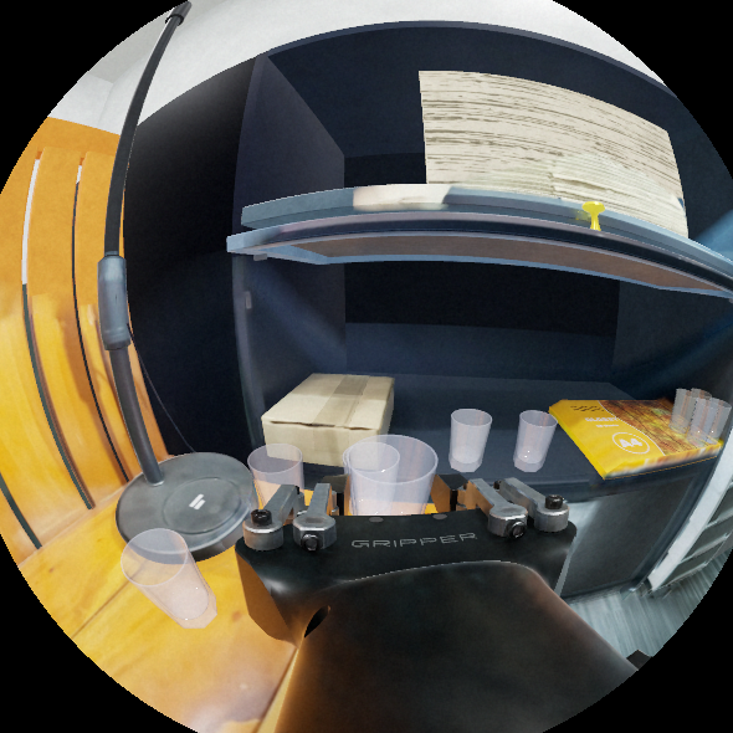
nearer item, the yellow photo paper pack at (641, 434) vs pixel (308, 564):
Pixel (308, 564).
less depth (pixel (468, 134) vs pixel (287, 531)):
Pixel (287, 531).
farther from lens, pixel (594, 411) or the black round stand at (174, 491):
Pixel (594, 411).
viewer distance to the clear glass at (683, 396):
24.6 cm.
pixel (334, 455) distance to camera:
34.0 cm.
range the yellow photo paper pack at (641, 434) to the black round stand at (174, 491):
64.6 cm.
